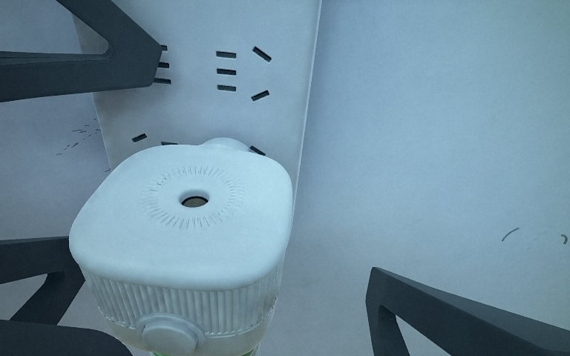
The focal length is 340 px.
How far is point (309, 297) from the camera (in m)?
0.25
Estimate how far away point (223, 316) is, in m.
0.09
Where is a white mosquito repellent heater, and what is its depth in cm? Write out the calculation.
Location: (151, 245)
Endpoints: (69, 246), (286, 246)
Size in pixels = 286 - 69 = 217 px
Real size: about 5.3 cm
Distance = focal length * real size / size in pixels = 340 * 5.3 / 217 = 8.3 cm
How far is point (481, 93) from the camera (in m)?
0.17
